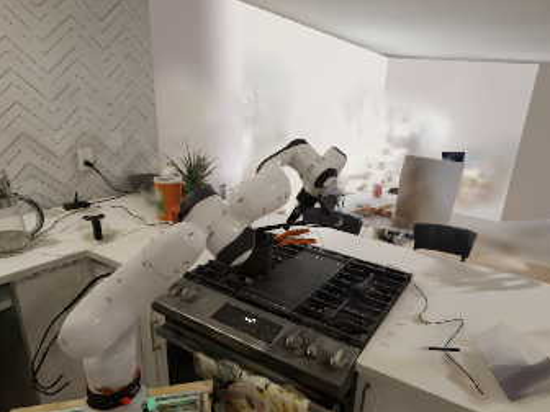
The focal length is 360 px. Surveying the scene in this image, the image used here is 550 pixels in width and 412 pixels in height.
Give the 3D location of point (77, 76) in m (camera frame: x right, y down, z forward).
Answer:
(-1.002, -0.684, 2.200)

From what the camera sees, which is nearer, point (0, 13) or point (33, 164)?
point (0, 13)

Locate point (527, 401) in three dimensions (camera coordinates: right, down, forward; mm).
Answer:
(676, 521, 829)

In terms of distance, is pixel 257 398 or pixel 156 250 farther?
pixel 257 398

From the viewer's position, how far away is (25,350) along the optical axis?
1.64m

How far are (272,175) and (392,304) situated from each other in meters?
0.69

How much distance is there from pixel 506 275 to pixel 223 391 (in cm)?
130.3

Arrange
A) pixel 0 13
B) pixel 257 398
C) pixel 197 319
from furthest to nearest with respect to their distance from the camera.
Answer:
pixel 0 13
pixel 197 319
pixel 257 398

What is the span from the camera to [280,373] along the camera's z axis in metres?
1.15

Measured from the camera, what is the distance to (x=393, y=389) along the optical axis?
0.98 metres

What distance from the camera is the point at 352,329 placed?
1167 millimetres

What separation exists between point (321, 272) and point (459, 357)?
616mm

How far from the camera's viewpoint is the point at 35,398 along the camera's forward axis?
170.7 cm

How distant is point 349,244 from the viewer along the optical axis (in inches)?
71.48

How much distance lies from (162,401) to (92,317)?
438mm

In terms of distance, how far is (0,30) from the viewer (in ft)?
6.30

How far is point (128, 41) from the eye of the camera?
2373 millimetres
